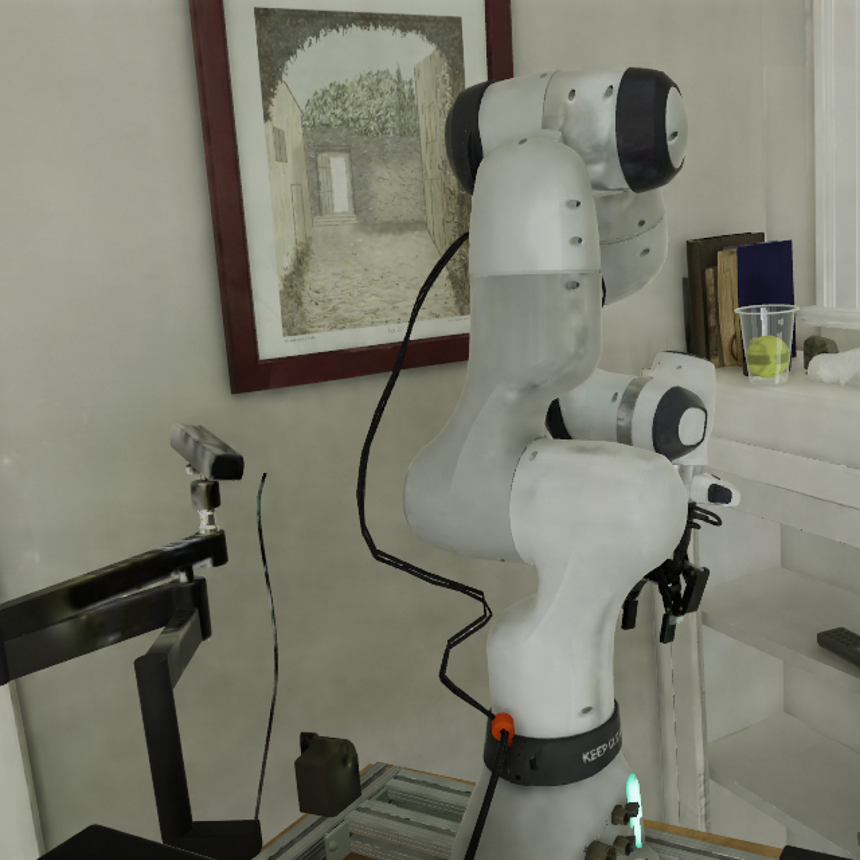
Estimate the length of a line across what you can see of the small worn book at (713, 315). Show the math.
Physical span ≈ 16.6 cm
Endpoints: (709, 267), (718, 368)
Span in the image = sqrt((718 - 709)^2 + (368 - 267)^2) = 101 px
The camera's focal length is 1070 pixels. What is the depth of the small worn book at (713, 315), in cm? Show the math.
Depth = focal length * physical span / span in the image = 1070 * 16.6 / 101 = 175.9 cm
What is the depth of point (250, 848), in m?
1.003
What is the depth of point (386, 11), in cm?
145.9
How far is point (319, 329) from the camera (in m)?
1.480
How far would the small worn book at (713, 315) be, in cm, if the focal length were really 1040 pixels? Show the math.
Depth = focal length * physical span / span in the image = 1040 * 16.6 / 101 = 170.9 cm
